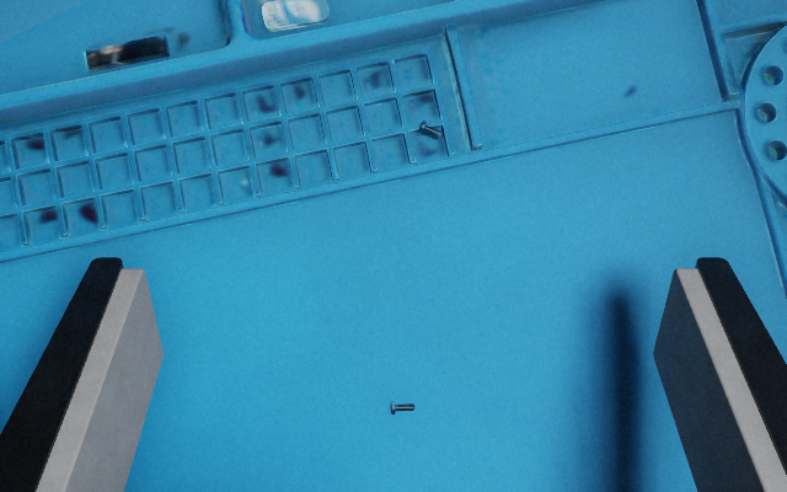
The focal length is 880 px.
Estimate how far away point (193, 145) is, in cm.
16.1
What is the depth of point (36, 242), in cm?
15.9
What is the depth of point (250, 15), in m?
0.164
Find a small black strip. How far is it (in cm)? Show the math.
Position in the image: (158, 43)
Endpoints: (87, 61), (168, 45)
Span in pixels = √((168 - 87)² + (61 - 45)²) = 83 px
Actual span ≈ 1.5 cm
Depth = focal length × actual span / span in pixels = 880 × 1.5 / 83 = 15.9 cm
